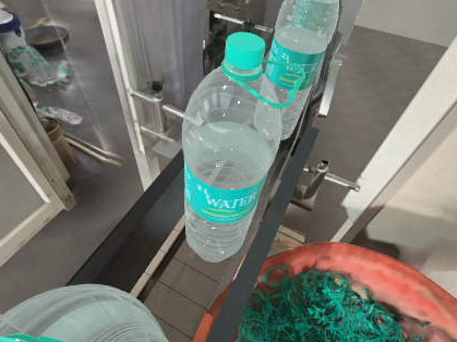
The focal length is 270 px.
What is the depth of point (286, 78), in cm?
48.1
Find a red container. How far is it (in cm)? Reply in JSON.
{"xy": [360, 266], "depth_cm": 42.2}
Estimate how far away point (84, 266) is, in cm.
25.3
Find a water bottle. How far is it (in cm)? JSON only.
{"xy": [219, 166], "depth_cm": 23.2}
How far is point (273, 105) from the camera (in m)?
0.185
